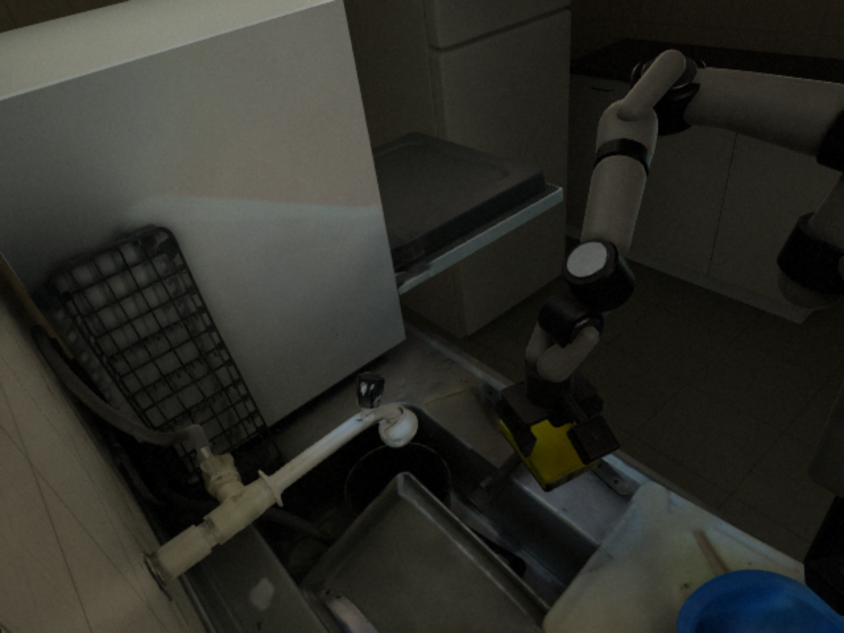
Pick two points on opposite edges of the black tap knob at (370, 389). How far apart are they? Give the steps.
Actual size ≈ 3.7 cm
Edges: (370, 371), (370, 408)
Apparent size = 408 - 371 = 37 px
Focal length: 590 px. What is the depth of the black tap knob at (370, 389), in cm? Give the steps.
Distance = focal length × actual size / apparent size = 590 × 3.7 / 37 = 59.0 cm
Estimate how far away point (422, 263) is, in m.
1.107
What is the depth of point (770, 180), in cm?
220.5
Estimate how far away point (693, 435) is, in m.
2.024
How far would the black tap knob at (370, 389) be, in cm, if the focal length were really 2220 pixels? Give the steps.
Distance = focal length × actual size / apparent size = 2220 × 3.7 / 37 = 222.0 cm
